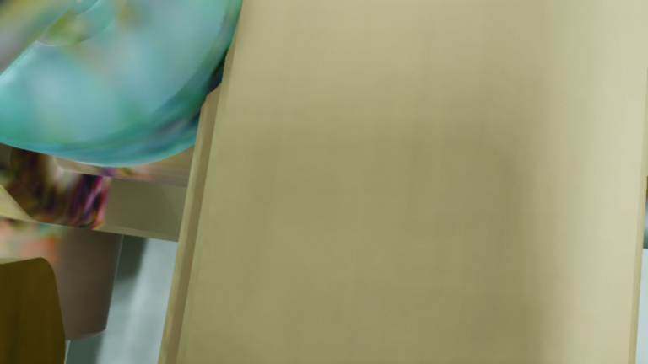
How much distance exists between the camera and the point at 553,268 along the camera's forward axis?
72mm

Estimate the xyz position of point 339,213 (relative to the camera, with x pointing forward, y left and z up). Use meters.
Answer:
(0.075, -0.002, -0.004)

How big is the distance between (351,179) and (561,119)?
0.03 meters

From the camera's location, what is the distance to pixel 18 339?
62 millimetres

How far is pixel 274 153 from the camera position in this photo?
0.252ft

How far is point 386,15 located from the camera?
0.257 ft

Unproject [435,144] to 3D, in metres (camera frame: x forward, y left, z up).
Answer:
(0.075, -0.014, 0.005)

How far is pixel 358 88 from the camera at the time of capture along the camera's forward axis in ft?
0.25

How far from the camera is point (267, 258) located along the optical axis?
7.5 centimetres

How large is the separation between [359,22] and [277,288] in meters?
0.04

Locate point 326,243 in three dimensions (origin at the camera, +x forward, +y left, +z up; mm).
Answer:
(75, 0, -8)

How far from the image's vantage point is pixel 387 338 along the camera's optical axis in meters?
0.07

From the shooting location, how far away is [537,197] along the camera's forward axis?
74mm

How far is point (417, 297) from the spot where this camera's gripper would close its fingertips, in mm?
5

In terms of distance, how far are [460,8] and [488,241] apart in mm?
31

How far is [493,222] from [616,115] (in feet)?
0.07

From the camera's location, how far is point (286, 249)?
75mm

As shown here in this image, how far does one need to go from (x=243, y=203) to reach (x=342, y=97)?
1.9 centimetres

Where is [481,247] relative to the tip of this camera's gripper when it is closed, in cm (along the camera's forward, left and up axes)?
(0.2, -1.3, 0.6)

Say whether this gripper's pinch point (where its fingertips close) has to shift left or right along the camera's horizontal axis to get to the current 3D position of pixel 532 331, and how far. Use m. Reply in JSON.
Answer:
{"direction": "right", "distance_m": 0.018}

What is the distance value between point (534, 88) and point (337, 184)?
0.03 metres
